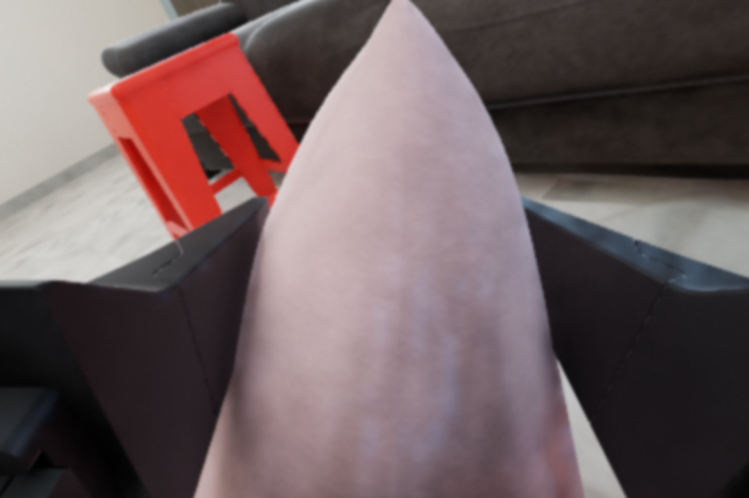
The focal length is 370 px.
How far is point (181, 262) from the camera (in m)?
0.067
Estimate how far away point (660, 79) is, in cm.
46.5
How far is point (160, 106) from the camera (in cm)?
62.1
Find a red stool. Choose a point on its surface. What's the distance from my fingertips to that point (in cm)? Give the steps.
Where the fingertips would meet: at (379, 213), depth ≈ 11.1 cm
Red stool: at (207, 74), depth ≈ 66.4 cm
Forward = object depth - fingertip depth = 66.4 - 11.1 = 55.3 cm
Right of the fingertips ≈ -24.5 cm
Down from the fingertips ≈ -25.4 cm
Total distance = sqrt(forward^2 + right^2 + down^2) = sqrt(55.3^2 + (-24.5)^2 + (-25.4)^2) = 65.6 cm
